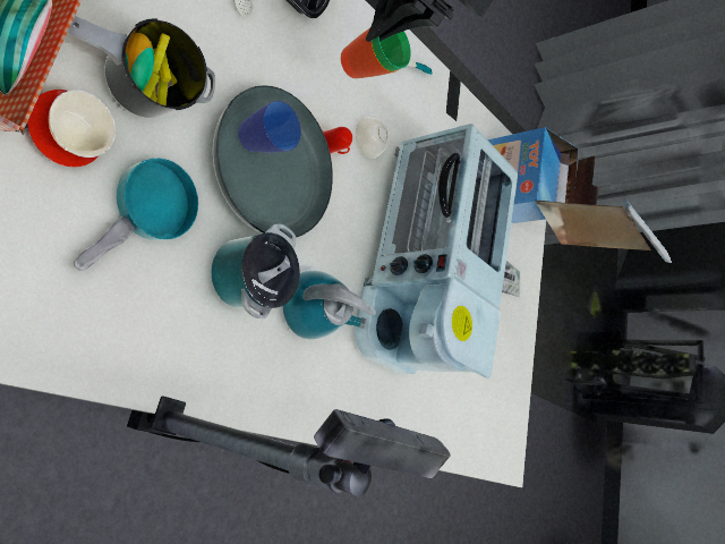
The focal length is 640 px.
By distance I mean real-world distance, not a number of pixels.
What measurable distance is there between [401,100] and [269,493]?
1.302 m

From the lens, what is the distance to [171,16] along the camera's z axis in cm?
94.9

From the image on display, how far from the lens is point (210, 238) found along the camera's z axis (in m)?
0.974

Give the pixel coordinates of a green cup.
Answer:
(397, 57)

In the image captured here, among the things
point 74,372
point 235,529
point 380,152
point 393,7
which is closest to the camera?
point 74,372

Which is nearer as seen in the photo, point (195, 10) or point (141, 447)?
point (195, 10)

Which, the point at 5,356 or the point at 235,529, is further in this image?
the point at 235,529

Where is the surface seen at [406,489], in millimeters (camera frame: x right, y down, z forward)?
(173, 862, 2546)

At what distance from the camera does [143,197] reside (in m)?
0.890

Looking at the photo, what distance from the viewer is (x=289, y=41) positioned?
3.712 ft

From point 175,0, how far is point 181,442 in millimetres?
1240

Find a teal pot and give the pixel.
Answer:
[228,274]

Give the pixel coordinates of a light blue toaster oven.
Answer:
(418, 329)

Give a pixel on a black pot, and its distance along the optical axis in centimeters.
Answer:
[190,62], 89.3 centimeters

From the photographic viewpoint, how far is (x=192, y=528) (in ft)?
5.912

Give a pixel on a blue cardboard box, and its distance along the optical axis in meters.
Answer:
[539, 152], 1.521 meters

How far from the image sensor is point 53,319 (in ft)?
2.589

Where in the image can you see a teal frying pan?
(153, 215)

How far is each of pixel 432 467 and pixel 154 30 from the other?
66.1cm

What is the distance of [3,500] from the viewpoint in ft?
4.735

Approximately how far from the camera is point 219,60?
101.1 cm

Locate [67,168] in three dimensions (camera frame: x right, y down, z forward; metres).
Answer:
(-0.376, -0.132, 0.815)

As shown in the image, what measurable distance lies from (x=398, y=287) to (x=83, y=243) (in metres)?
0.569
